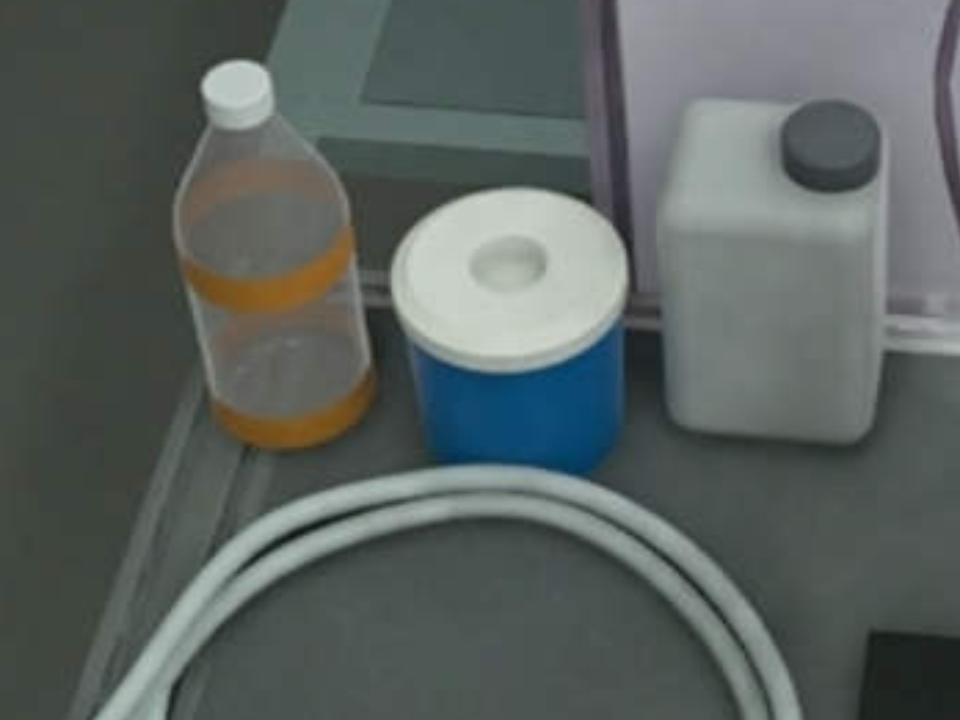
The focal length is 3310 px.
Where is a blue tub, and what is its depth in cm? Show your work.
Position in the image: (497, 417)
Edge pixels: (422, 413), (623, 390)
Apparent span = √((623 - 422)² + (413 - 390)²) = 202 px
Physical span ≈ 9.9 cm
Depth = focal length · physical span / apparent span = 3310 · 9.9 / 202 = 162.2 cm
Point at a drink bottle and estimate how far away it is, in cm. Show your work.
Position in the image: (296, 213)
Edge pixels: (190, 296), (355, 267)
Apparent span = √((355 - 190)² + (296 - 267)²) = 168 px
Physical span ≈ 8.0 cm
Depth = focal length · physical span / apparent span = 3310 · 8.0 / 168 = 157.6 cm
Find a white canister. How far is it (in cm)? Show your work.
Position in the image: (779, 263)
Edge pixels: (767, 438), (775, 105)
Apparent span = √((775 - 767)² + (438 - 105)²) = 333 px
Physical span ≈ 17.2 cm
Depth = focal length · physical span / apparent span = 3310 · 17.2 / 333 = 171.0 cm
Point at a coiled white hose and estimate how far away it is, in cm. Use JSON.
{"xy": [495, 495], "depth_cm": 162.1}
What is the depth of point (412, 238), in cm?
160.8
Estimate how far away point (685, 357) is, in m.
1.615
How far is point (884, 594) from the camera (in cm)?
158.8
